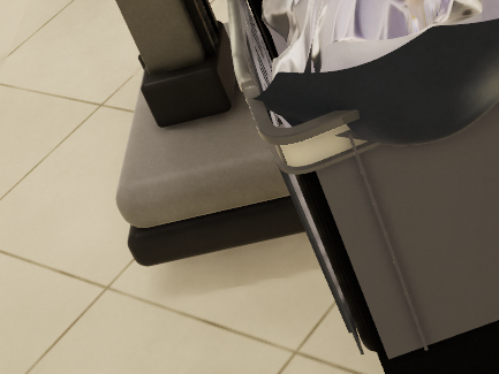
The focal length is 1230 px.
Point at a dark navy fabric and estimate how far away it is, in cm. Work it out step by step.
Position in the image: (445, 76)
Edges: (419, 35), (453, 134)
Size in pixels = sqrt((453 - 419)^2 + (134 - 35)^2) = 105 px
True size ≈ 9.4 cm
Distance = focal length * true size / size in pixels = 1230 * 9.4 / 105 = 110.1 cm
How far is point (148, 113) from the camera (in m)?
2.053
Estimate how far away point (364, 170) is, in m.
1.112
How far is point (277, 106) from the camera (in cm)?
111.5
